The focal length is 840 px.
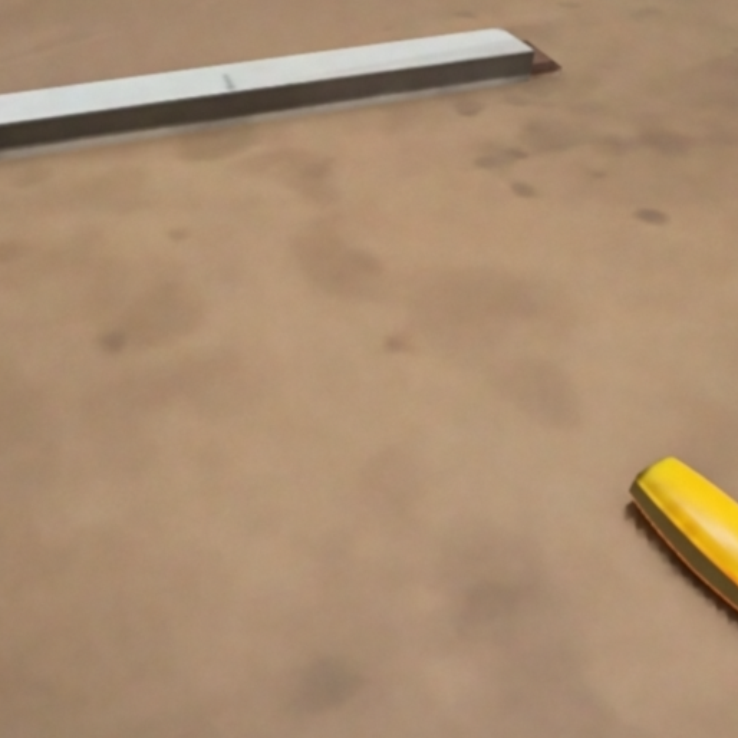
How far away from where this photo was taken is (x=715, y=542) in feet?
1.166

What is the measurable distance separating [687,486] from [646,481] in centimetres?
1.5

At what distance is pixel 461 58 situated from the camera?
2.289 feet

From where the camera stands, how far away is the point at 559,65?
73.9 centimetres

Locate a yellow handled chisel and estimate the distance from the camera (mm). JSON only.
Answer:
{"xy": [737, 567], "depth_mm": 349}

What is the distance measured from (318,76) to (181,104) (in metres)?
0.112

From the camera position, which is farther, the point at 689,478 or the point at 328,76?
the point at 328,76

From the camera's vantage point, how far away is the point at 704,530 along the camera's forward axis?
35.9 cm

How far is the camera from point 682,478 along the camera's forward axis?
37.6cm

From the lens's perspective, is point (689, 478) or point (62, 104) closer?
point (689, 478)

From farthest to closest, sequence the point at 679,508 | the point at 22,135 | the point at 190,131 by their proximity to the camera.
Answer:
1. the point at 190,131
2. the point at 22,135
3. the point at 679,508

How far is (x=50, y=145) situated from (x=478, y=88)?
35.4 centimetres

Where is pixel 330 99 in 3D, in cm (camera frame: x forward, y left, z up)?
(67.1, 3.2, 21.6)

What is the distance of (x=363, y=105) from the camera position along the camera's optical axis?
2.249 ft

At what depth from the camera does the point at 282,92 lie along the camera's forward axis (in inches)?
25.59

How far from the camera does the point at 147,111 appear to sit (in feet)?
2.023

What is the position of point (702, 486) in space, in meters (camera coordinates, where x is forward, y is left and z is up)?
(0.373, -0.138, -0.049)
